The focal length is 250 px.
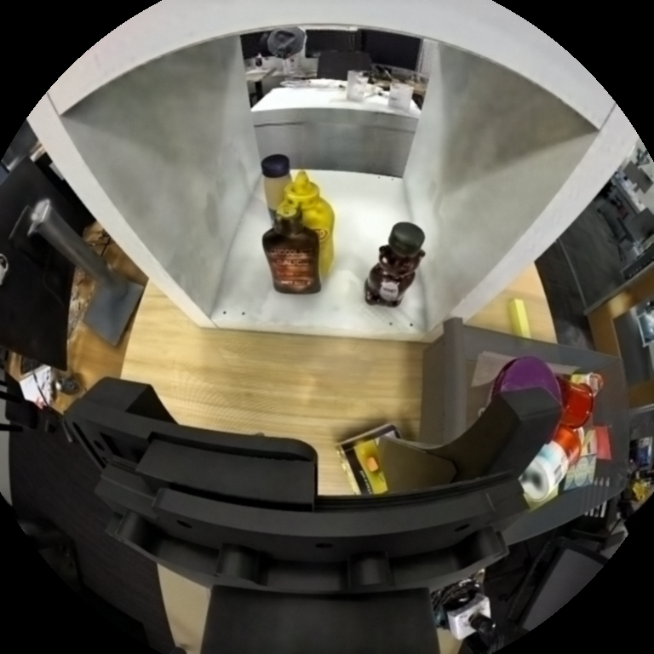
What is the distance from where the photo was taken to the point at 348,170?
26.84 inches

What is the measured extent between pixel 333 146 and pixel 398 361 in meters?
0.632

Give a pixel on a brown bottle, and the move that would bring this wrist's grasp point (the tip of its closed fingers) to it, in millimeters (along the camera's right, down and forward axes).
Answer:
[289,251], offset (-40, -159, 132)

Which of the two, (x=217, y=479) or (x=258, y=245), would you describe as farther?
(x=258, y=245)

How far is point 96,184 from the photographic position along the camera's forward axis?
11.4 centimetres

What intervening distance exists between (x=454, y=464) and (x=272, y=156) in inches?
13.99

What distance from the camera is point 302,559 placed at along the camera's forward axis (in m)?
0.028

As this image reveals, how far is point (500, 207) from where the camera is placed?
0.176 meters

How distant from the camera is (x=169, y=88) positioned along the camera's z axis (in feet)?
0.462

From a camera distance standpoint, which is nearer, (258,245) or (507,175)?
(507,175)

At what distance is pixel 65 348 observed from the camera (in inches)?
13.48

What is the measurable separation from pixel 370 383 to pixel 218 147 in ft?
1.414

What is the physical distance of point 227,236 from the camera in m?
0.393

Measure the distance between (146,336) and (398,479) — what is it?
18.58 inches

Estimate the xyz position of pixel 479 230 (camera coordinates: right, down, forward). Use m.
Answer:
(0.159, -0.101, 0.218)

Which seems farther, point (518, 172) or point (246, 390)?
point (246, 390)

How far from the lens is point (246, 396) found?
1.180 ft

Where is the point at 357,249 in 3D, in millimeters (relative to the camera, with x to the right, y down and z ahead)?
(52, -132, 416)

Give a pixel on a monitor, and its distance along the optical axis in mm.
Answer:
(112, 304), 540 mm
